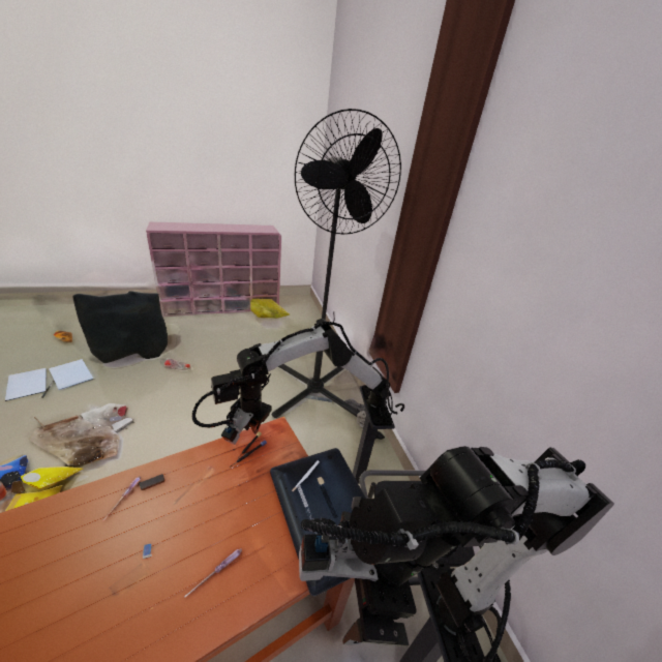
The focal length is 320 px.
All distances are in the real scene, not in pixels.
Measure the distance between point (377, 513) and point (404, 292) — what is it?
44.85 inches

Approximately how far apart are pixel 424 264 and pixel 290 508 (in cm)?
93.5

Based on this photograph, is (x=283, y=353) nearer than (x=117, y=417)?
Yes

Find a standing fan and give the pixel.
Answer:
(325, 173)

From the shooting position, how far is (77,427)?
1461mm

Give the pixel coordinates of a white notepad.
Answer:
[25, 382]

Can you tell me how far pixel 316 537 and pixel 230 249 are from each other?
7.250ft

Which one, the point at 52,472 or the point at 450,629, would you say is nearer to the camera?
the point at 450,629

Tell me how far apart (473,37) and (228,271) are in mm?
1911

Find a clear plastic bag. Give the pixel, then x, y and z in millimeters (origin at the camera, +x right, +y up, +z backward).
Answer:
(56, 441), at (-1189, -477, -1396)

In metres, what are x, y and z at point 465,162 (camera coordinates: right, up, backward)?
(0.427, 0.532, -1.020)

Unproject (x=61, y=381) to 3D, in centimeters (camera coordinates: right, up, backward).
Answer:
(-144.0, -26.8, -172.3)

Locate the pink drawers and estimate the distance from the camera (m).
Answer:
(230, 262), 2.356 m

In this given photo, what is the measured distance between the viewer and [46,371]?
177.4 cm

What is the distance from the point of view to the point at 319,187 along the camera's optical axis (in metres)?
1.18

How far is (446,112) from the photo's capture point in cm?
106.5

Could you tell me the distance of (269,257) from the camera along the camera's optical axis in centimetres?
243.7

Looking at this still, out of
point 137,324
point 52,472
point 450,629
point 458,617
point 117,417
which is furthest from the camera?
point 137,324

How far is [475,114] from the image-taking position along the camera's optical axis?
950 millimetres

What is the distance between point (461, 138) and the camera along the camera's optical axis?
100.3cm

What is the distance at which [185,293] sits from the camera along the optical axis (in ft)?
7.75

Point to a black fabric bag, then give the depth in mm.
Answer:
(134, 314), 1838 mm
